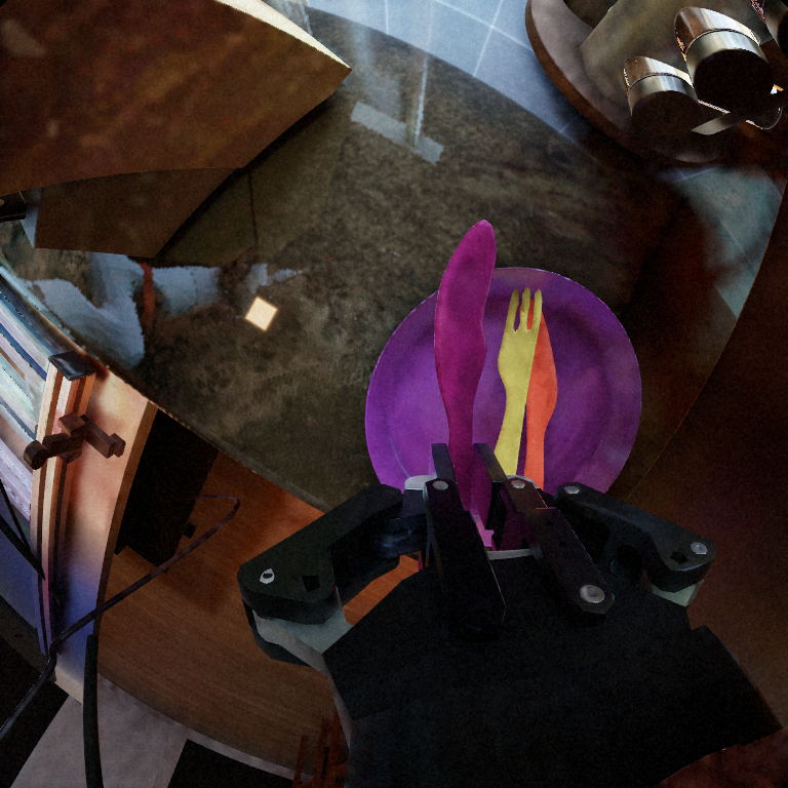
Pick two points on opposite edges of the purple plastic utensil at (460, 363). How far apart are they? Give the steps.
Actual size ≈ 2.0 cm
Edges: (435, 361), (484, 366)
Apparent size = √((484 - 435)² + (366 - 361)²) = 49 px
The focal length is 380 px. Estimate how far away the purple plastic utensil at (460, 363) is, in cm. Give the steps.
Depth = focal length · actual size / apparent size = 380 · 2.0 / 49 = 15.5 cm
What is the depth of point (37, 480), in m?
0.276
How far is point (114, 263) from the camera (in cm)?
22.1
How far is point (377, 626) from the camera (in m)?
0.069
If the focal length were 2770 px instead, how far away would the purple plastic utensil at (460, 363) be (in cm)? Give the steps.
Depth = focal length · actual size / apparent size = 2770 · 2.0 / 49 = 113.1 cm
